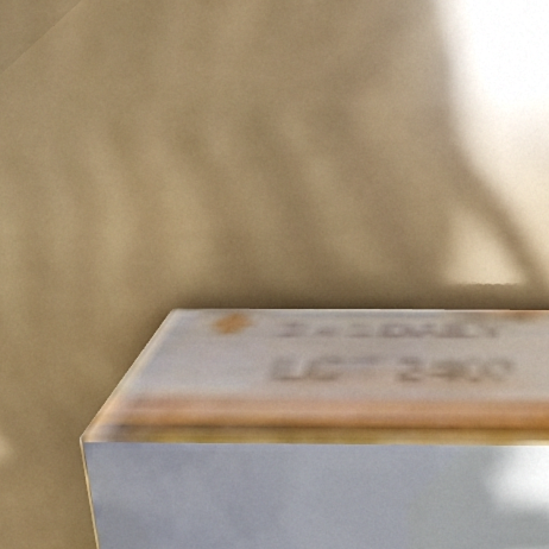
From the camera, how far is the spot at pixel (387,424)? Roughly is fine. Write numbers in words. Five inches
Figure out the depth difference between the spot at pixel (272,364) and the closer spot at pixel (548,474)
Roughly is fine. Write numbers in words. One inch
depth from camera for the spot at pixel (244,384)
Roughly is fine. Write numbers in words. Six inches
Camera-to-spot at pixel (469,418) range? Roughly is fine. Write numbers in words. Five inches
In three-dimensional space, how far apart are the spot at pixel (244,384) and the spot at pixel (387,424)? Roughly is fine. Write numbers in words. One inch
